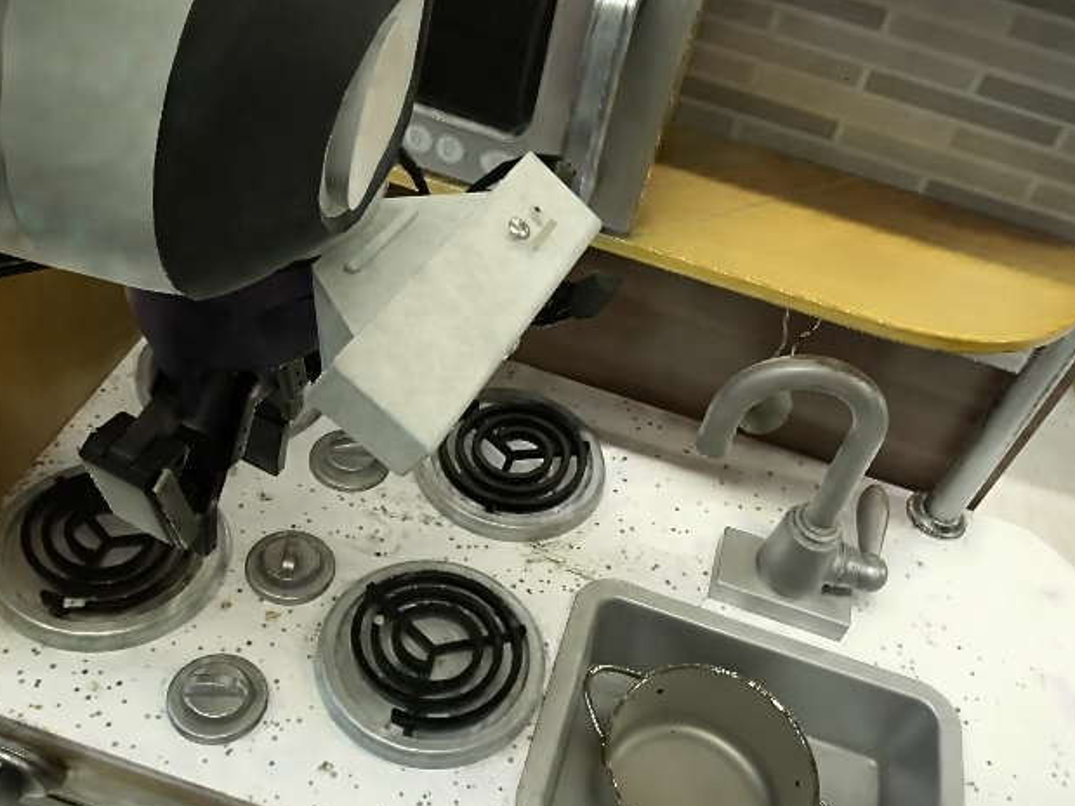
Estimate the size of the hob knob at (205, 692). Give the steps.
Physical span ≈ 3.4 cm
Opposite edges: (182, 692), (247, 692)
Span in the image = 247 − 182 = 65 px
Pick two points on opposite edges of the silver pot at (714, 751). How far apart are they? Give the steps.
Physical span ≈ 13.2 cm
Opposite edges: (596, 785), (814, 759)
Span in the image = √((814 − 596)² + (785 − 759)²) = 220 px
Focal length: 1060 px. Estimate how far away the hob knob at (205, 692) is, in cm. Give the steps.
Distance from the camera = focal length × physical span / span in the image = 1060 × 3.4 / 65 = 55.4 cm
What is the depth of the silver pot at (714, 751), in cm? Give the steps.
Distance from the camera = focal length × physical span / span in the image = 1060 × 13.2 / 220 = 63.6 cm
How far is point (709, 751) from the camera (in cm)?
69.4
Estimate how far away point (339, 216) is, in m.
0.219
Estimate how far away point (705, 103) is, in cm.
61.3
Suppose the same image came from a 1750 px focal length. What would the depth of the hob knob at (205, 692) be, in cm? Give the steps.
Distance from the camera = focal length × physical span / span in the image = 1750 × 3.4 / 65 = 91.5 cm
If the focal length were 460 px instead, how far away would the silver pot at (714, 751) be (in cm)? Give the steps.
Distance from the camera = focal length × physical span / span in the image = 460 × 13.2 / 220 = 27.6 cm
